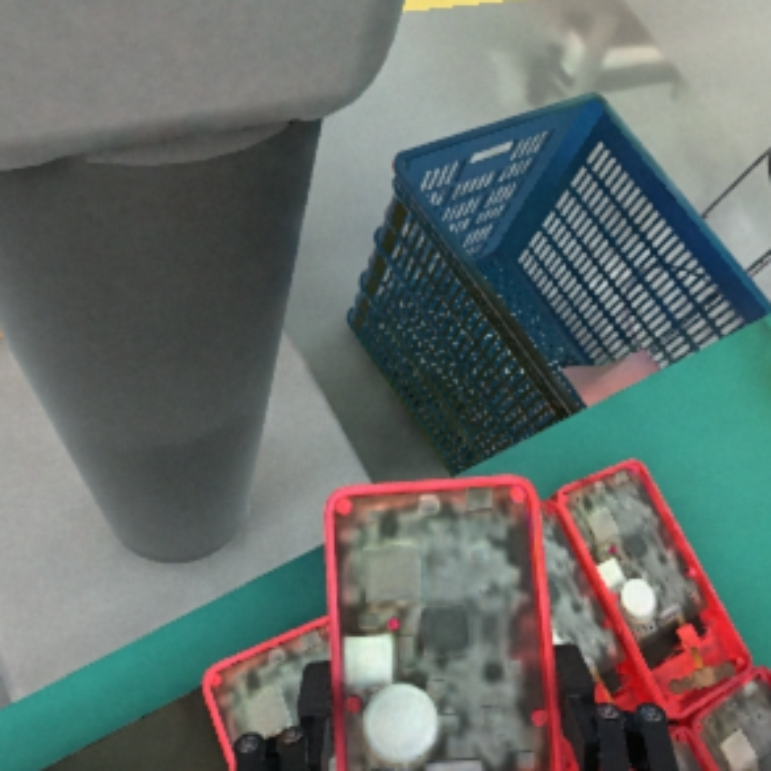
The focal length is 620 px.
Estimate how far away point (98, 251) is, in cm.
23.2
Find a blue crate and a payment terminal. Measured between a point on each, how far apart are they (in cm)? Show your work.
Blue crate: pixel (556, 172), depth ≈ 121.2 cm
Payment terminal: pixel (659, 630), depth ≈ 31.6 cm
Offset across the image ≈ 66.8 cm
Depth offset = 121.2 - 31.6 = 89.6 cm
Straight-line distance = √(offset across the image² + depth offset²) = √(66.8² + 89.6²) = 111.8 cm
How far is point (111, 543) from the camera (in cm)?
72.9
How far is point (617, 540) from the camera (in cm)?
32.7
